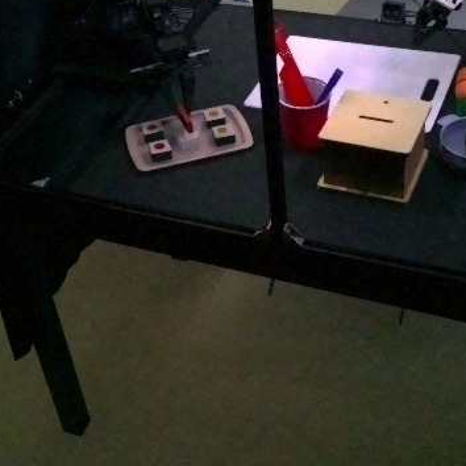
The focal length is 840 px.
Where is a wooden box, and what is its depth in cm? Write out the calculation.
Pixel: (375, 144)
Edges: (364, 200), (381, 94)
Span in the image = √((381 - 364)² + (200 - 94)²) = 107 px
Actual span ≈ 18.3 cm
Depth = focal length × actual span / span in the image = 840 × 18.3 / 107 = 143.7 cm
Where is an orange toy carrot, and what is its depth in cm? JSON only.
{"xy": [462, 91], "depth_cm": 154.3}
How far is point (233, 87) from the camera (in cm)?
170.6
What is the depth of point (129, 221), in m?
1.412
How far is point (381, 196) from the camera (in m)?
1.370
